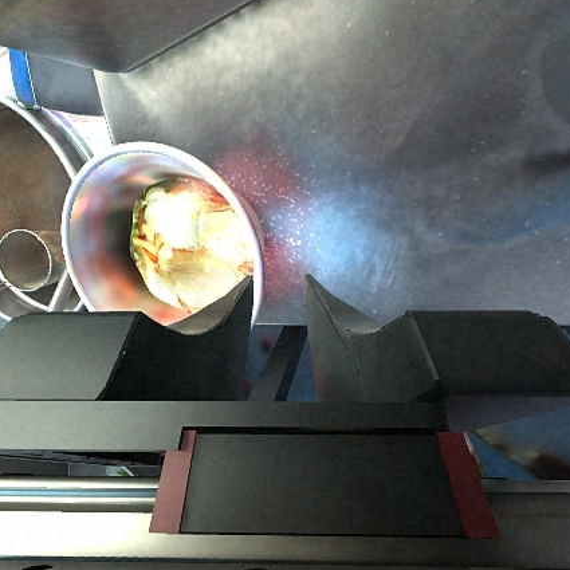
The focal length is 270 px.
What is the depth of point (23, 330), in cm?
3.6
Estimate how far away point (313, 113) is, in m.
0.221
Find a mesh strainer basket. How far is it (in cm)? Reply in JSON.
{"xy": [15, 267], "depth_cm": 61.4}
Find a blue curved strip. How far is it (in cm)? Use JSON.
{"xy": [16, 69], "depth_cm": 39.0}
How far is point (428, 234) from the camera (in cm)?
21.8
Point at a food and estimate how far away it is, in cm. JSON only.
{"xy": [175, 223], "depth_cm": 20.5}
